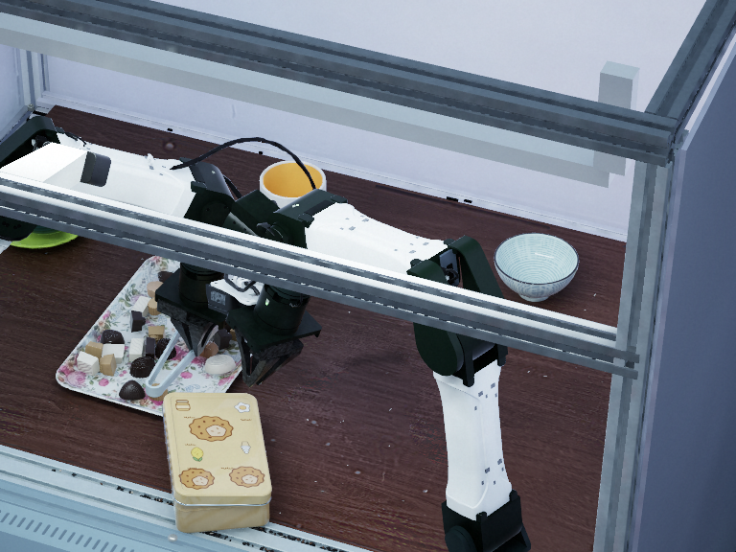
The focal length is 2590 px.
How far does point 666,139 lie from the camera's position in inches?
84.31

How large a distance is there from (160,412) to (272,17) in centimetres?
67.3

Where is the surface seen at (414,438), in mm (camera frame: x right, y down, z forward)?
(59, 206, 3285)

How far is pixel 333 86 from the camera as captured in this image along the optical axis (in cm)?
224.2

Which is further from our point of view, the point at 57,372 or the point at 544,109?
the point at 57,372

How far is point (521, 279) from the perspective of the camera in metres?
3.52

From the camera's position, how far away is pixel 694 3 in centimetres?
340.1

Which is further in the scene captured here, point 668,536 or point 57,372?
point 57,372

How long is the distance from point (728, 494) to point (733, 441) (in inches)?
4.18

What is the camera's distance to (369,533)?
10.329 feet

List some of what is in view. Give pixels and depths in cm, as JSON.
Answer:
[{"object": "light blue bowl", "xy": [525, 265], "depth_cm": 353.1}, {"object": "tan box", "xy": [195, 517], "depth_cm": 312.6}, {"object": "white chocolate", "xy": [212, 367], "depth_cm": 336.7}, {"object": "pale yellow lid", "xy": [228, 463], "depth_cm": 315.7}]

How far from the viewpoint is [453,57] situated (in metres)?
3.60

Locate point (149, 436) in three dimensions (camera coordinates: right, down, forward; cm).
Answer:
(-27.7, 20.3, 328.3)

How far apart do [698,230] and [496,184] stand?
1367mm

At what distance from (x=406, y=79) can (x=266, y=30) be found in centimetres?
14.2

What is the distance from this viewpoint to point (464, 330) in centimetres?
234.8

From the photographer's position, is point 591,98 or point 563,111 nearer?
point 563,111

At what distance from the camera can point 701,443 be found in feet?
8.90
